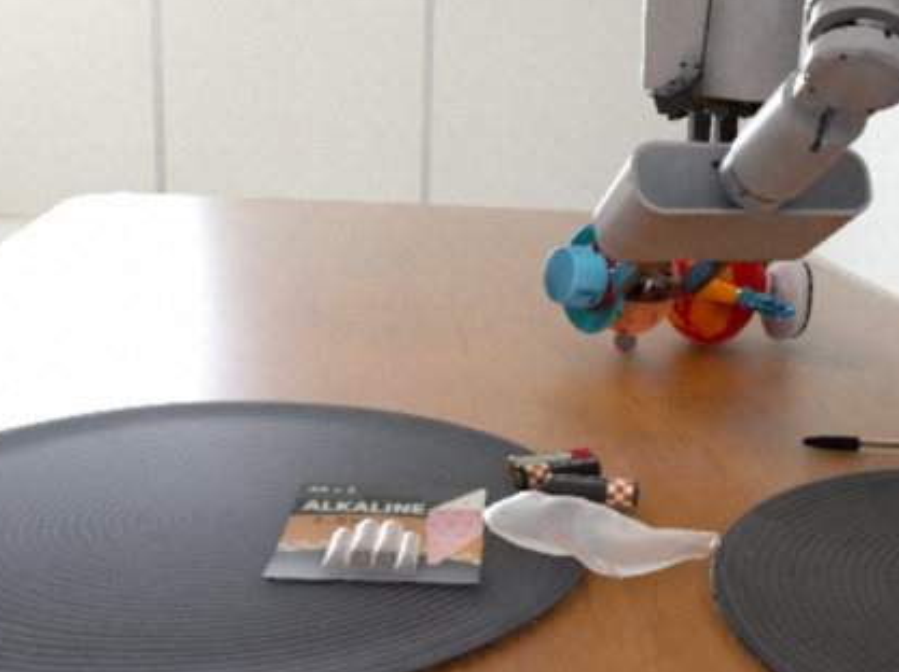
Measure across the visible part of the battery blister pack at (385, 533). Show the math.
Real span ≈ 9.7 cm
Opposite edges: (284, 530), (482, 536)
Apparent span = √((482 - 284)² + (536 - 530)²) = 198 px
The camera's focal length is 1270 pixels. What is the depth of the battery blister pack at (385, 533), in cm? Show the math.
Distance = focal length × real span / apparent span = 1270 × 9.7 / 198 = 62.2 cm
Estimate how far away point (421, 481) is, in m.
0.71
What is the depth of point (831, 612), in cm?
57.4
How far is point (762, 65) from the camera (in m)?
0.95
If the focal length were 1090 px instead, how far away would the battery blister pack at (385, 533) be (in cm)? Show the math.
Distance = focal length × real span / apparent span = 1090 × 9.7 / 198 = 53.4 cm
